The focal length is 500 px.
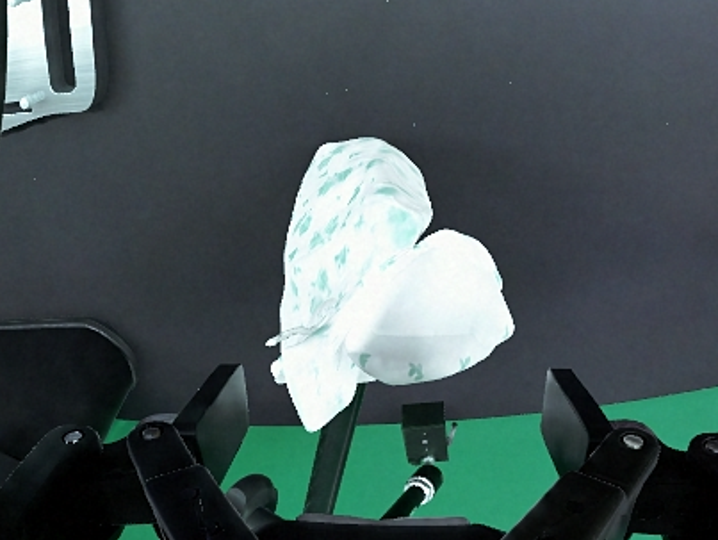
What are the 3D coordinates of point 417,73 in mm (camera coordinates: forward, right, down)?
(333, 40, -140)

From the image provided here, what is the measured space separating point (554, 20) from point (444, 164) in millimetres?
138

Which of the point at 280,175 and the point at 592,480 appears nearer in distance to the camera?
the point at 592,480

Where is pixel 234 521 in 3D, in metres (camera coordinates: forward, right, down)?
(0.066, -0.019, 0.037)

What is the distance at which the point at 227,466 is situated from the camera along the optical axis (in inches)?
4.78

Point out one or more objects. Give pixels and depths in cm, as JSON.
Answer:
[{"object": "white cloth", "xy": [380, 282], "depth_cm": 20.8}]

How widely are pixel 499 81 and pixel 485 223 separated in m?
0.119

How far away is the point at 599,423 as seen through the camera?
99mm

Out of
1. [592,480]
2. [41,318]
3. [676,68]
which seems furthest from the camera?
[41,318]

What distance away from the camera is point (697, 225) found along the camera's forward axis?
0.376 m

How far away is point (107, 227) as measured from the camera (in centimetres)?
42.7

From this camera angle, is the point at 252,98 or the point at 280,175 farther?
the point at 280,175

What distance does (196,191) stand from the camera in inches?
15.75

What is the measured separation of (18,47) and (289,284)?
0.997 feet

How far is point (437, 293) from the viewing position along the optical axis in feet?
0.628

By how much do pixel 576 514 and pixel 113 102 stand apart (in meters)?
0.416

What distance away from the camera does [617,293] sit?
0.424 metres

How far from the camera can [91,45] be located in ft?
1.020
